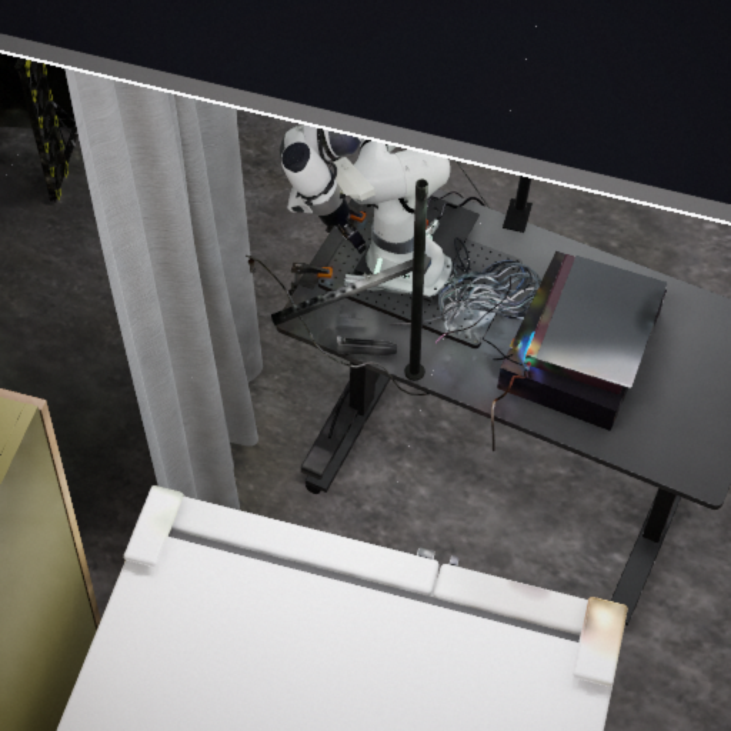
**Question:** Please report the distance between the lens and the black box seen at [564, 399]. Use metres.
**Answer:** About 3.88 meters from the camera.

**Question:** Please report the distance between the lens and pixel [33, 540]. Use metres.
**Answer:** About 2.43 meters from the camera.

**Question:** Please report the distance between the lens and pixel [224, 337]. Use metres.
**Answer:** About 4.26 meters from the camera.

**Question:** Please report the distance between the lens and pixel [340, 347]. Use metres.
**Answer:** About 3.98 meters from the camera.

